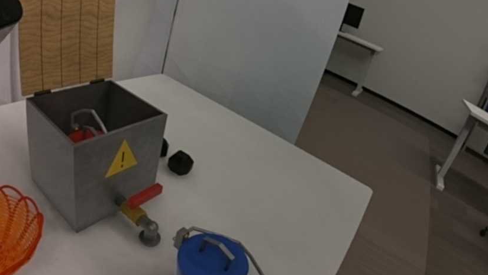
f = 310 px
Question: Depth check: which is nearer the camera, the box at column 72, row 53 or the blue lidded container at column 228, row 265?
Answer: blue lidded container

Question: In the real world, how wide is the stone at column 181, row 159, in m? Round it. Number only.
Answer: 0.04

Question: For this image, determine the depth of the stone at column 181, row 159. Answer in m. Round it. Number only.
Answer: 0.45

